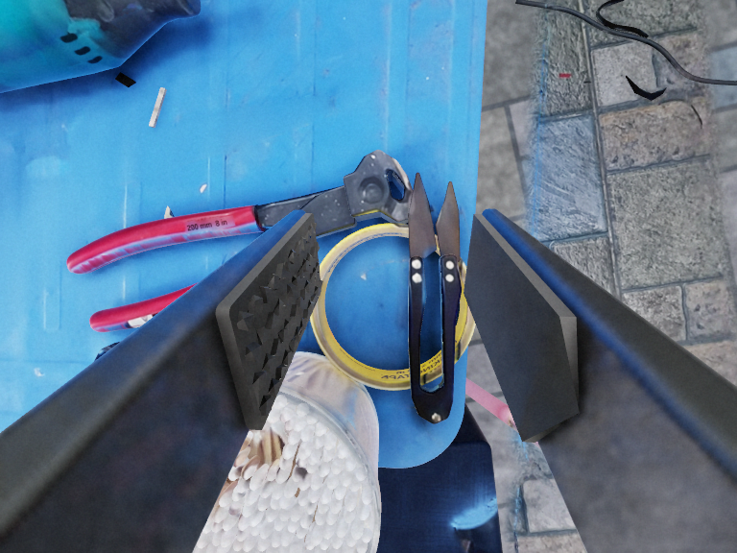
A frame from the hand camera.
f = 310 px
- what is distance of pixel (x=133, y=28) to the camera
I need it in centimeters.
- Close to 15.9 cm.
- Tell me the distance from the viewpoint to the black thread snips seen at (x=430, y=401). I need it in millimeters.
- Looks like 155 mm.
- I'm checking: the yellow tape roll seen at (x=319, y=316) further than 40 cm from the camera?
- no
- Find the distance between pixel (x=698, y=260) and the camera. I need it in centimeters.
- That's 63.4 cm.
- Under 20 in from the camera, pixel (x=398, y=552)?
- yes
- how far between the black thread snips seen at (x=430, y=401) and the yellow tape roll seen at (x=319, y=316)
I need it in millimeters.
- I'd say 71 mm.
